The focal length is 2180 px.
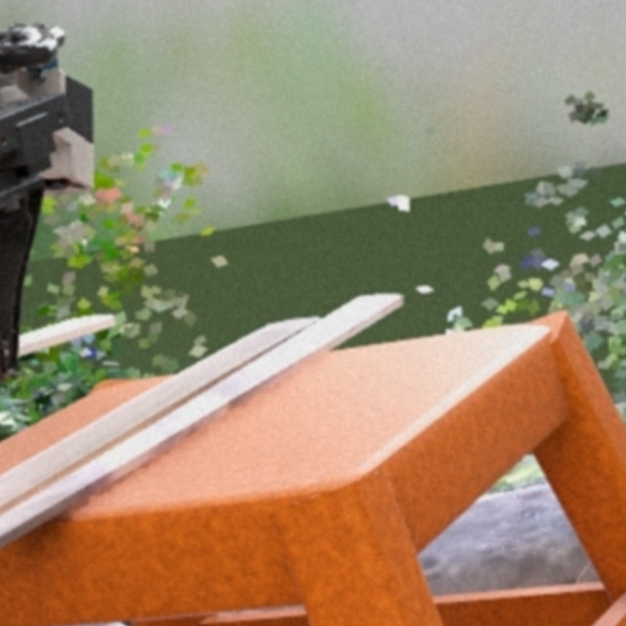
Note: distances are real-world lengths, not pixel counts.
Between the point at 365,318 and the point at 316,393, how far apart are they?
13.1cm

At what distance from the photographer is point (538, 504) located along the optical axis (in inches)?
53.66

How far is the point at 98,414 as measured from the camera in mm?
885

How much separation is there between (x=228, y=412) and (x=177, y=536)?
0.138 m

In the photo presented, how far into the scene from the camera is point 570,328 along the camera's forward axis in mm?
867

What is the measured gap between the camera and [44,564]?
71.5cm

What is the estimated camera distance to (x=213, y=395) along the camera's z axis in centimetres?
83.6

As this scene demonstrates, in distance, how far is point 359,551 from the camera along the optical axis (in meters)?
0.663

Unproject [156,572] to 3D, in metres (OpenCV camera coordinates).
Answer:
(-0.050, 0.084, 0.698)

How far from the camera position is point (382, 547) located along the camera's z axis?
66.7 cm

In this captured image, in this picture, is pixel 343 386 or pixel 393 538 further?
pixel 343 386

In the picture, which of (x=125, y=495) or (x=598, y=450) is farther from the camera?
(x=598, y=450)

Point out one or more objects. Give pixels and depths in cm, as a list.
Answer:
- orange stool [190, 542]: 69.0 cm

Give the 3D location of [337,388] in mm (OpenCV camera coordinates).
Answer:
(9, 29, 824)

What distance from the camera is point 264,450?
742 mm

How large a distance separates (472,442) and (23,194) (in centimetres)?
20.4

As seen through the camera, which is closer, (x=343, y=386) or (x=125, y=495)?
(x=125, y=495)

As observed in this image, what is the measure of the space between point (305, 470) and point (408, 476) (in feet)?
0.115
